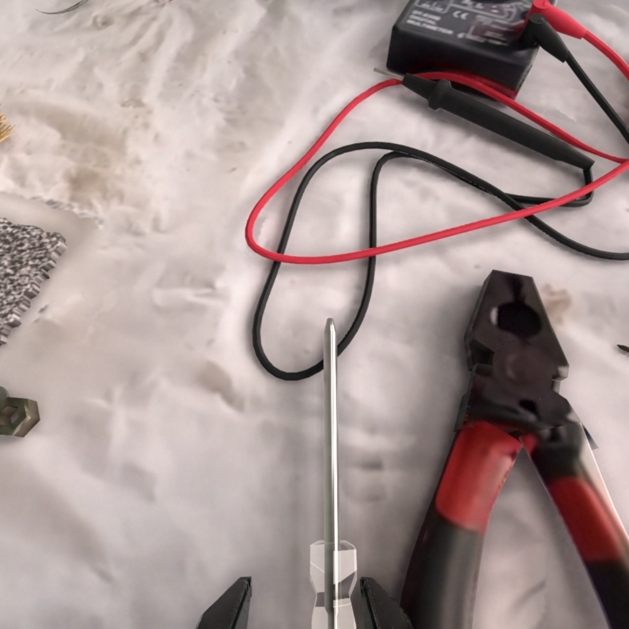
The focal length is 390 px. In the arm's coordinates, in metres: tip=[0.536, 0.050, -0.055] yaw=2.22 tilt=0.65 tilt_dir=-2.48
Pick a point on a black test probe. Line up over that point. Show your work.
Black test probe: at (477, 115)
Spot straight below the gripper: (307, 574)
Error right in the picture ≈ 0.083 m
Error up in the picture ≈ 0.194 m
Picture right, in the arm's axes = (cos(yaw), sin(yaw)) = (cos(2.22), sin(2.22)) = (-0.605, 0.797)
Picture up, in the arm's axes = (-sin(yaw), cos(yaw)) = (-0.797, -0.605)
Move = error right × picture right + error up × picture up = 0.083 × (-0.605, 0.797) + 0.194 × (-0.797, -0.605) = (-0.205, -0.051) m
Target = tip + move = (0.536, 0.050) + (-0.205, -0.051) = (0.331, -0.001) m
Distance to move = √((-0.205)² + (-0.051)²) = 0.211 m
Lined up before the move (within 0.02 m)? 0.211 ≥ 0.02, so no
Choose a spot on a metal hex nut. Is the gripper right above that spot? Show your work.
Metal hex nut: at (24, 406)
Spot straight below the gripper: (307, 574)
Error right in the picture ≈ -0.103 m
Error up in the picture ≈ 0.052 m
Picture right, in the arm's axes = (cos(yaw), sin(yaw)) = (cos(2.22), sin(2.22)) = (-0.605, 0.797)
Picture up, in the arm's axes = (-sin(yaw), cos(yaw)) = (-0.797, -0.605)
Move = error right × picture right + error up × picture up = -0.103 × (-0.605, 0.797) + 0.052 × (-0.797, -0.605) = (0.021, -0.114) m
Target = tip + move = (0.536, 0.050) + (0.021, -0.114) = (0.557, -0.064) m
Distance to move = √(0.021² + (-0.114)²) = 0.116 m
Lined up (within 0.02 m)? 0.116 ≥ 0.02, so no
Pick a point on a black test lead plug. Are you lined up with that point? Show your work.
Black test lead plug: at (550, 37)
Spot straight below the gripper: (307, 574)
Error right in the picture ≈ 0.114 m
Error up in the picture ≈ 0.220 m
Picture right, in the arm's axes = (cos(yaw), sin(yaw)) = (cos(2.22), sin(2.22)) = (-0.605, 0.797)
Picture up, in the arm's axes = (-sin(yaw), cos(yaw)) = (-0.797, -0.605)
Move = error right × picture right + error up × picture up = 0.114 × (-0.605, 0.797) + 0.220 × (-0.797, -0.605) = (-0.244, -0.042) m
Target = tip + move = (0.536, 0.050) + (-0.244, -0.042) = (0.292, 0.008) m
Distance to move = √((-0.244)² + (-0.042)²) = 0.248 m
Lined up (within 0.02 m)? 0.248 ≥ 0.02, so no
